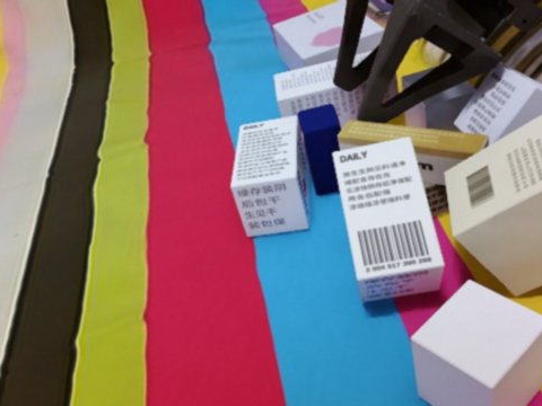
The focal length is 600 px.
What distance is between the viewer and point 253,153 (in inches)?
14.66

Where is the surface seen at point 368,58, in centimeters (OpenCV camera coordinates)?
(6.3, -9.4, 39.4)

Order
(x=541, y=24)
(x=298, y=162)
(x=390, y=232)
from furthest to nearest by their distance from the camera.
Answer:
(x=541, y=24) > (x=298, y=162) > (x=390, y=232)

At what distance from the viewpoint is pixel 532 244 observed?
0.900ft

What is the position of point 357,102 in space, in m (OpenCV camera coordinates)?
(0.062, -0.072, 0.432)

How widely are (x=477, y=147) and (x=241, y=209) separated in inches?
5.36

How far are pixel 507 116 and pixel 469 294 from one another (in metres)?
0.12

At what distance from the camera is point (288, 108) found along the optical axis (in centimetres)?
43.2

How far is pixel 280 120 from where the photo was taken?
1.301 feet

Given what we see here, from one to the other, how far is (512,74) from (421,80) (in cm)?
4.7

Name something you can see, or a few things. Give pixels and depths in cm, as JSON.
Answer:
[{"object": "plain white box", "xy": [507, 345], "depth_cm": 23.1}]

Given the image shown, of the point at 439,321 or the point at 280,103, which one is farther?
the point at 280,103

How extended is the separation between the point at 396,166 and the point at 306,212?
0.08 m

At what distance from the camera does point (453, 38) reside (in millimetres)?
324

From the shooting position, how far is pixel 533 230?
0.884ft

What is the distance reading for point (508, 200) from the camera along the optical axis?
0.872ft

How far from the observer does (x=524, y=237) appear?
0.27 m

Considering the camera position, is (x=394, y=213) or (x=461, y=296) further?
(x=394, y=213)
